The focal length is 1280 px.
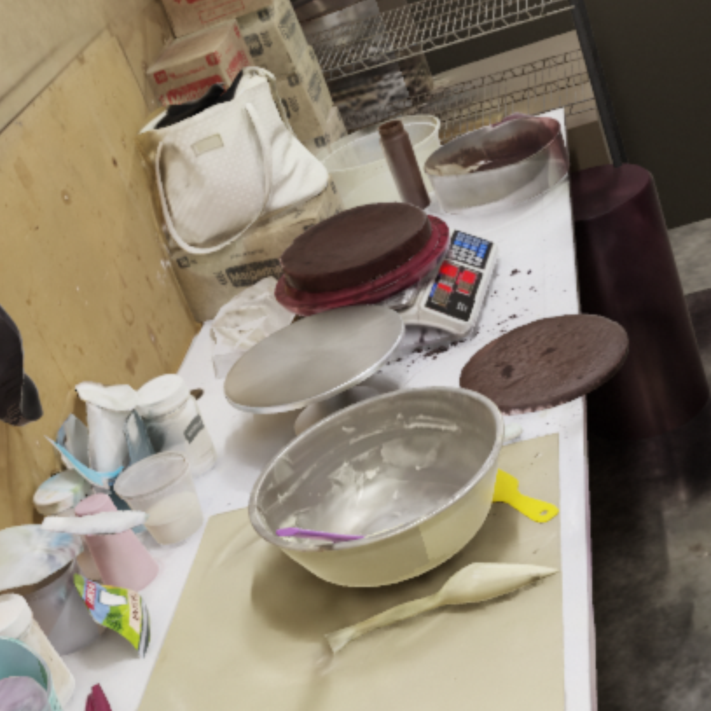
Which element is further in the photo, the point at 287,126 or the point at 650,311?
the point at 650,311

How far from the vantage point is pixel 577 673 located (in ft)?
4.46

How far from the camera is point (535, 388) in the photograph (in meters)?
1.91

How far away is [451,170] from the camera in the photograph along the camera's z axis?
283.4cm

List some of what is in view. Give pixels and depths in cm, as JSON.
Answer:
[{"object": "silver cake turntable", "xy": [287, 378], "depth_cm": 198.3}]

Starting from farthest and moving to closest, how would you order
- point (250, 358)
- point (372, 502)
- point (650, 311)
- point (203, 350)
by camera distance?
point (650, 311) → point (203, 350) → point (250, 358) → point (372, 502)

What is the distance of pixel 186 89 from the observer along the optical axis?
8.842 ft

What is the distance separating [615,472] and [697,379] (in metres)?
0.33

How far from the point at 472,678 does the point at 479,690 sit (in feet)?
0.08

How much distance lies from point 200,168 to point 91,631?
1.03 metres

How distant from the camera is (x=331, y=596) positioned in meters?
1.65

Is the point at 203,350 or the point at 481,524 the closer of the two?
the point at 481,524

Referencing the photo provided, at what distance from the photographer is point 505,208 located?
8.570 feet

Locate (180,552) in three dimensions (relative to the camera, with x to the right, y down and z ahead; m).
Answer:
(-0.256, 0.289, 1.882)

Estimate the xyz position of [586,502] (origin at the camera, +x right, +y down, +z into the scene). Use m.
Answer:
(0.297, 0.189, 1.636)

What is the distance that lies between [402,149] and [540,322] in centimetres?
76.3

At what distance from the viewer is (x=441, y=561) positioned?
5.164 ft

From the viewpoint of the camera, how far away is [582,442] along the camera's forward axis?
1752 millimetres
